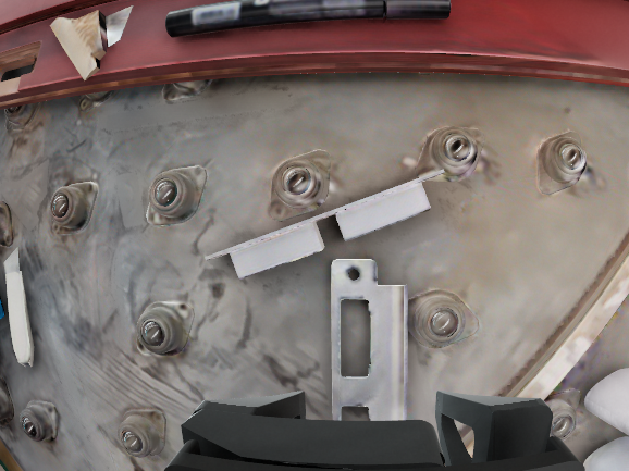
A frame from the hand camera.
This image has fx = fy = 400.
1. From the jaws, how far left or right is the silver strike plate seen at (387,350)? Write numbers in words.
right by one centimetre
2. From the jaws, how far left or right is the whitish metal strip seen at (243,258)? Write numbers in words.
left by six centimetres
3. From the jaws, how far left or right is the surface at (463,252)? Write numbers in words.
right by five centimetres
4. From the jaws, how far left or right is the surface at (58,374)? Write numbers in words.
left by twenty-one centimetres
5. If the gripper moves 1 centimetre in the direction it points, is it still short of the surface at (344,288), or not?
yep
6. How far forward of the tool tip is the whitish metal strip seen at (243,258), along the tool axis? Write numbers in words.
two centimetres
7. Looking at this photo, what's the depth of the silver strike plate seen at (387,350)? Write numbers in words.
twenty centimetres
